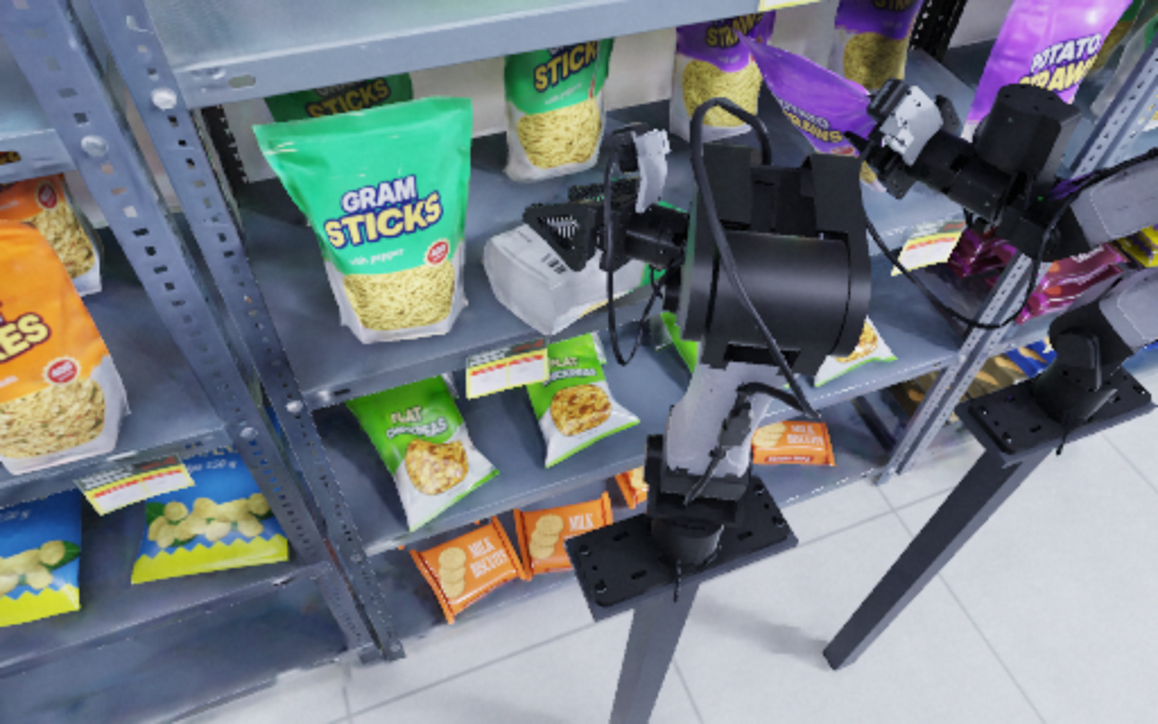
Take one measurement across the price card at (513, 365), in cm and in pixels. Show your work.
Physical span ~ 10.1 cm
Opposite edges: (466, 377), (547, 357)
Apparent span = sqrt((547 - 466)**2 + (377 - 357)**2) = 83 px
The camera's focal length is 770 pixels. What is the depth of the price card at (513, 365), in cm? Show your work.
Depth = focal length * physical span / apparent span = 770 * 10.1 / 83 = 93.7 cm
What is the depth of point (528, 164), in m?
1.047
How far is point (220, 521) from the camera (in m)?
1.104
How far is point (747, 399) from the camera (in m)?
0.486
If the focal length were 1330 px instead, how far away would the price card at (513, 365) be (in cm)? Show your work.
Depth = focal length * physical span / apparent span = 1330 * 10.1 / 83 = 161.8 cm
